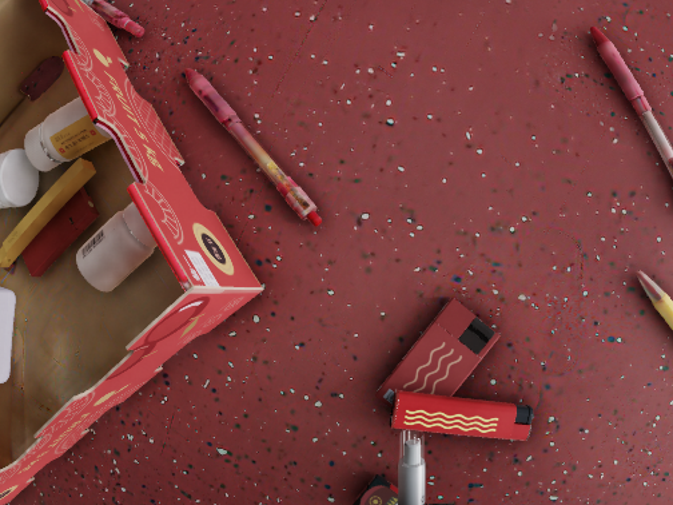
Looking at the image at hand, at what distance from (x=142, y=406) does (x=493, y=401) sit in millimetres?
222

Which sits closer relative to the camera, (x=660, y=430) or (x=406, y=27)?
(x=660, y=430)

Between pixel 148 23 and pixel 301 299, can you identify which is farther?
pixel 148 23

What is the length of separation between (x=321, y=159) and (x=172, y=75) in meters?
0.125

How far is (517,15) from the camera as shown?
0.927ft

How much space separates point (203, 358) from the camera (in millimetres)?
300

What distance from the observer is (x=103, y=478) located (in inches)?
12.14

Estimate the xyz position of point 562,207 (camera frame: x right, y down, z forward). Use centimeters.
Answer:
(12.8, -2.8, 26.8)

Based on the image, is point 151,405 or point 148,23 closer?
point 151,405

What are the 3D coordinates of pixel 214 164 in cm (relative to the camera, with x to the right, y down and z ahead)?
(-7.7, -5.6, 30.9)

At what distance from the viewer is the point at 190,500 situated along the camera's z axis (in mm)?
296

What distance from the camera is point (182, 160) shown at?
1.006 ft

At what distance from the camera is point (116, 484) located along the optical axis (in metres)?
0.306

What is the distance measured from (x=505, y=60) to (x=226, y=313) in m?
0.223

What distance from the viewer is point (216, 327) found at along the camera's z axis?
30.0 centimetres

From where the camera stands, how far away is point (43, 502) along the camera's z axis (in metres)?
0.318

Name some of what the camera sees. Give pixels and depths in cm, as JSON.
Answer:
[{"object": "flat red box", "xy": [39, 257], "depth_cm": 31.4}, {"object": "long yellow case", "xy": [74, 185], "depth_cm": 30.2}]

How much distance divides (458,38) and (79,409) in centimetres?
30.3
